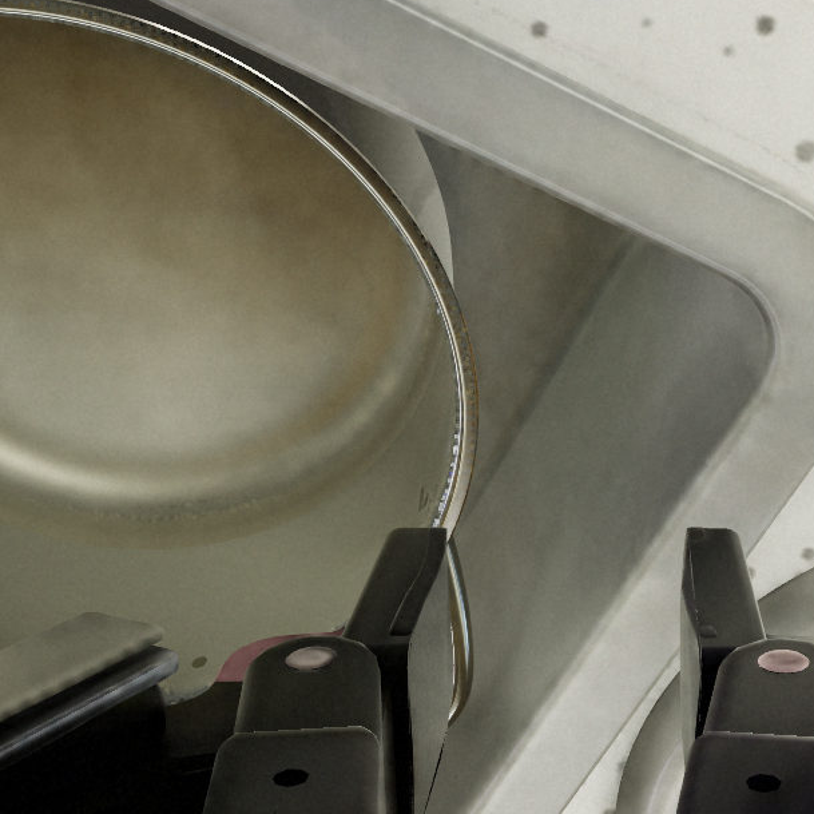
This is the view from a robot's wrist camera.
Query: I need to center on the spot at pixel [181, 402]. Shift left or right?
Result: left
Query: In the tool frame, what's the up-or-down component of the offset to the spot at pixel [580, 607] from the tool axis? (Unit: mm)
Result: down by 30 millimeters
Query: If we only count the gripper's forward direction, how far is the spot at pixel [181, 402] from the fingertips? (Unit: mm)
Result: 121 millimeters
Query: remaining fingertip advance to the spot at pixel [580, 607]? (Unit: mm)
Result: 69 millimeters
